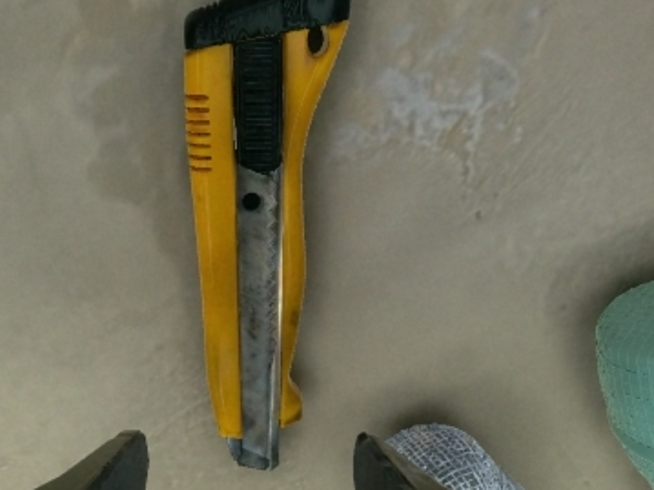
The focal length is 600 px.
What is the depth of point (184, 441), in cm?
21.2
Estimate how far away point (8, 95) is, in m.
0.161
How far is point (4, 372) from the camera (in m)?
0.200
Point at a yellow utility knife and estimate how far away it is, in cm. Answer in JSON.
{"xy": [266, 108], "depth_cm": 14.5}
